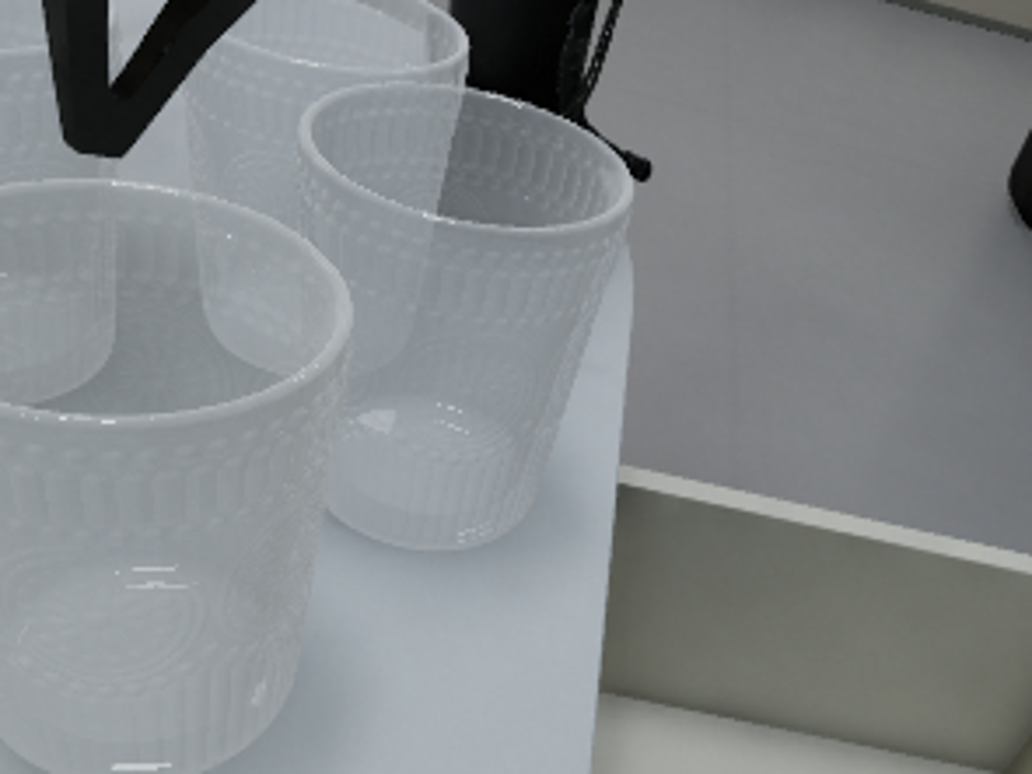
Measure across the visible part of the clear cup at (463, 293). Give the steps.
Actual size ≈ 11.9 cm
Opposite edges: (463, 88), (463, 549)
Size in pixels = 549 - 88 = 461 px
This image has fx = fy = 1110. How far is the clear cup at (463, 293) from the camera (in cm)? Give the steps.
Distance from the camera = focal length * actual size / size in pixels = 1110 * 11.9 / 461 = 28.7 cm
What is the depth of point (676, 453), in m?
1.029
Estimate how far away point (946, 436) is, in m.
1.157
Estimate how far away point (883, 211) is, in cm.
158.0
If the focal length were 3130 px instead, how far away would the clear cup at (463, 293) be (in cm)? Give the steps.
Distance from the camera = focal length * actual size / size in pixels = 3130 * 11.9 / 461 = 80.8 cm
